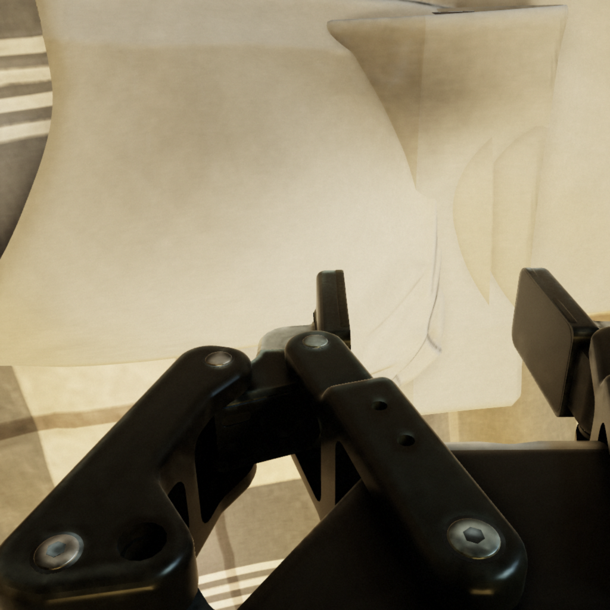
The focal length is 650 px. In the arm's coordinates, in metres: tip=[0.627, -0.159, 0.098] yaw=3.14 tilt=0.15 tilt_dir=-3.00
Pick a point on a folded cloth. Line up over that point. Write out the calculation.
Folded cloth: at (488, 65)
Going straight down, the gripper lands at: (353, 206)
Error right in the image ≈ 0.050 m
Error up in the image ≈ 0.050 m
Image right, in the arm's axes = (cos(yaw), sin(yaw)) = (cos(3.14), sin(3.14)) = (-1.000, 0.002)
Image up, in the arm's axes = (-sin(yaw), cos(yaw)) = (-0.002, -1.000)
Move = error right × image right + error up × image up = 0.050 × (-1.000, 0.002) + 0.050 × (-0.002, -1.000) = (-0.050, -0.050) m
Target = tip + move = (0.627, -0.159) + (-0.050, -0.050) = (0.577, -0.209) m
Length of the move = √((-0.050)² + (-0.050)²) = 0.071 m
Lined up before moving (within 0.02 m)? 0.071 ≥ 0.02, so no
